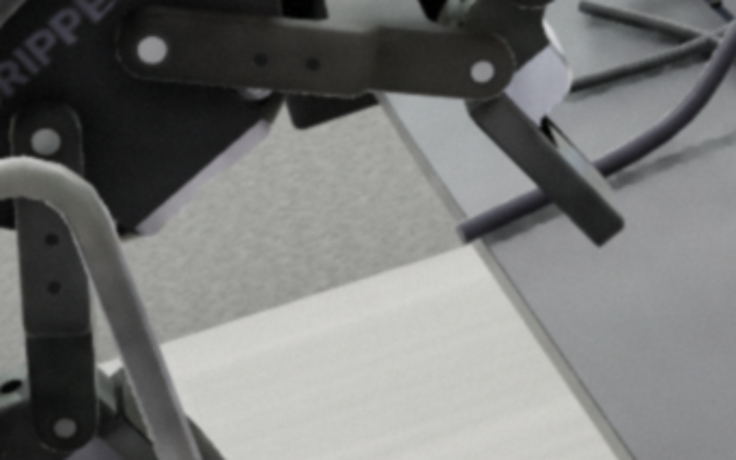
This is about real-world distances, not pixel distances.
the point at (620,20) / the point at (674,286) distance ... 22 centimetres.
closer: the point at (72,310) or the point at (674,286) ... The point at (72,310).
the point at (620,20) depth ... 112 centimetres.
foreground pick, the point at (730,443) vs the point at (478,248) ... The point at (730,443).
camera-to-point at (457,56) distance ... 46 centimetres.
the point at (569,153) z distance from camera ... 49 centimetres.
